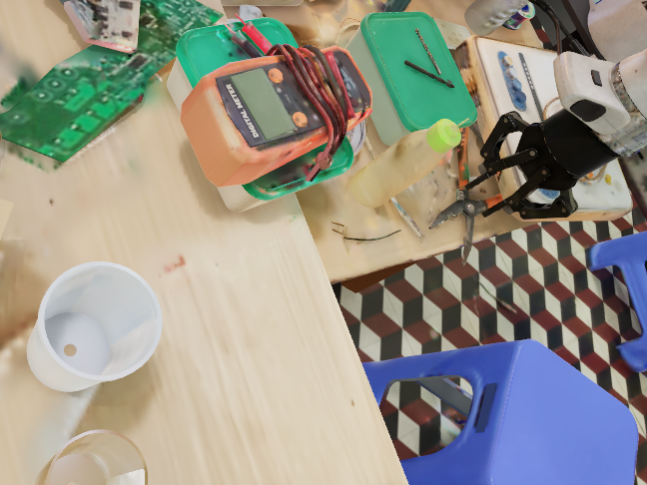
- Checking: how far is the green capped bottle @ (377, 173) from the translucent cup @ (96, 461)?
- 43.3 centimetres
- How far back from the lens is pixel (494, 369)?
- 112.8 centimetres
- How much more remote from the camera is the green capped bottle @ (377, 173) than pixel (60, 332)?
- 25.9 centimetres
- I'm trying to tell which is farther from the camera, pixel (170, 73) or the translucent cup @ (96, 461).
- Pixel (170, 73)
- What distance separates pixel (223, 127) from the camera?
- 53.5 centimetres
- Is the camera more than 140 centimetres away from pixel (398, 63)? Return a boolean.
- False
